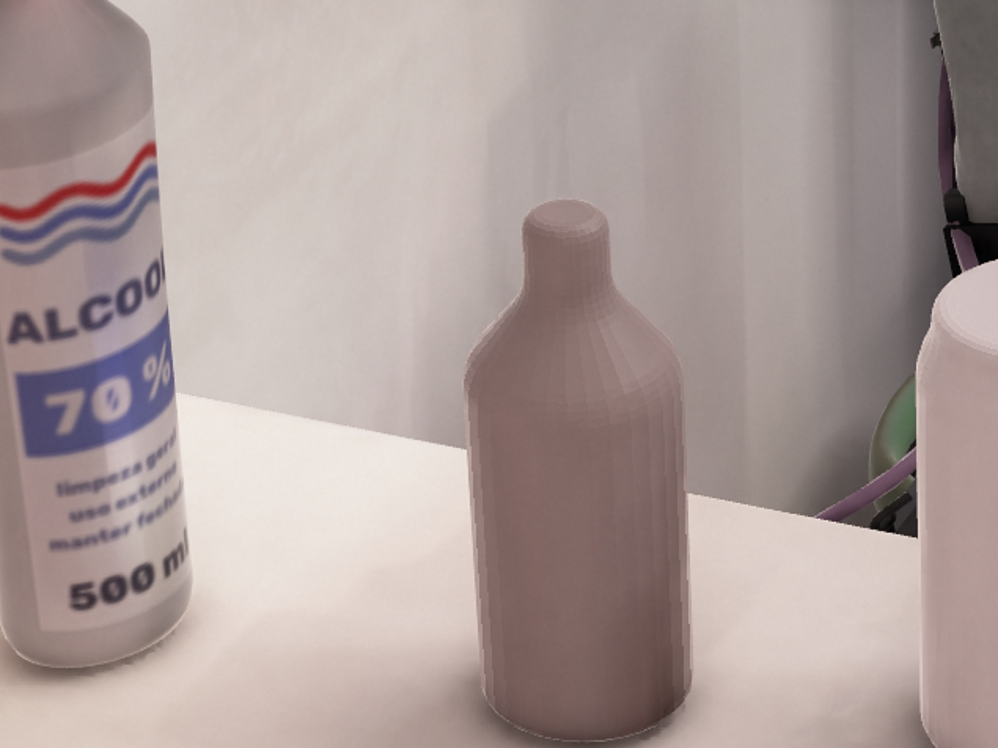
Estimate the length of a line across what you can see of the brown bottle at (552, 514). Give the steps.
Physical size ≈ 6.7 cm
Edges: (471, 517), (688, 510)
Size in pixels = √((688 - 471)² + (517 - 510)²) = 217 px
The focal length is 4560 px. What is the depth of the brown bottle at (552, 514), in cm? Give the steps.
Distance = focal length · physical size / size in pixels = 4560 · 6.7 / 217 = 140.8 cm
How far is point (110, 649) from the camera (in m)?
1.481
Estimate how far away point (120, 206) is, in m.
1.415
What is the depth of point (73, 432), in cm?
143.9
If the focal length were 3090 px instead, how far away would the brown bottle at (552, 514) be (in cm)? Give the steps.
Distance = focal length · physical size / size in pixels = 3090 · 6.7 / 217 = 95.4 cm
